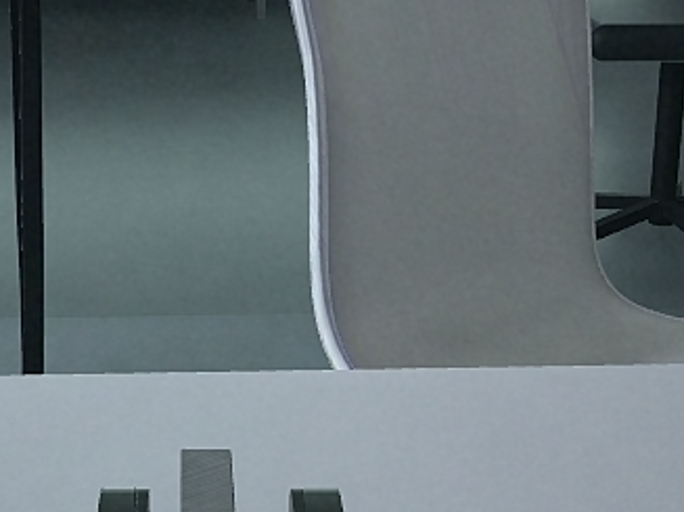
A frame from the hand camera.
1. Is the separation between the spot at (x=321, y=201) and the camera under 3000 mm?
yes
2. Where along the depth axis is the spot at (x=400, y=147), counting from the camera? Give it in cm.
140.0 cm
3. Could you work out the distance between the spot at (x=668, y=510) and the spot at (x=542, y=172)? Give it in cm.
108.1 cm
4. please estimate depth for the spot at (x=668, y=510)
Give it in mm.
528 mm
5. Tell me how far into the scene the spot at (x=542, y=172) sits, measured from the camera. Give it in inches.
62.7 in
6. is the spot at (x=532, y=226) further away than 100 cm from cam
yes
